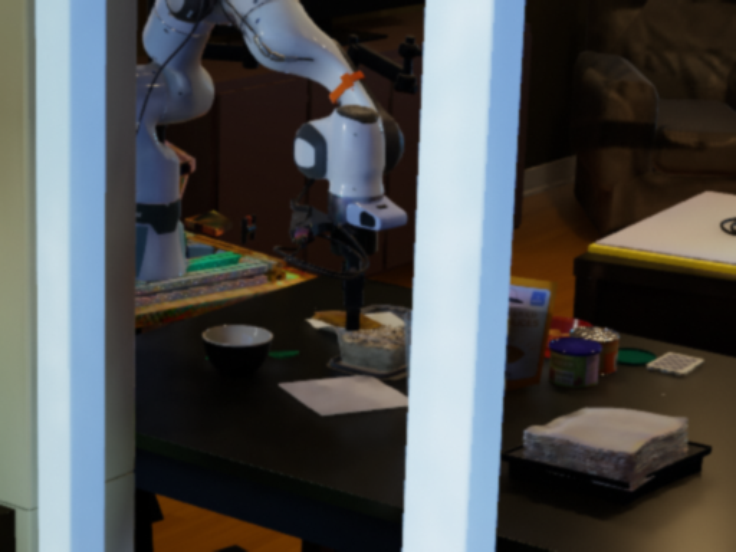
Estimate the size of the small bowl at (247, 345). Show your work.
Real size ~ 10.1 cm
Edges: (205, 351), (268, 351)
Size in pixels = 268 - 205 = 63 px
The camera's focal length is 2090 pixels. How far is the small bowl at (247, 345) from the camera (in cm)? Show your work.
Distance = focal length * real size / size in pixels = 2090 * 10.1 / 63 = 335.1 cm
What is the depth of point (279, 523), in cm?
303.9
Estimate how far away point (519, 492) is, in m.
2.94
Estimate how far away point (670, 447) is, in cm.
294.9
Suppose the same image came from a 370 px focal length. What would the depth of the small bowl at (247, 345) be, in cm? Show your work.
Distance = focal length * real size / size in pixels = 370 * 10.1 / 63 = 59.3 cm
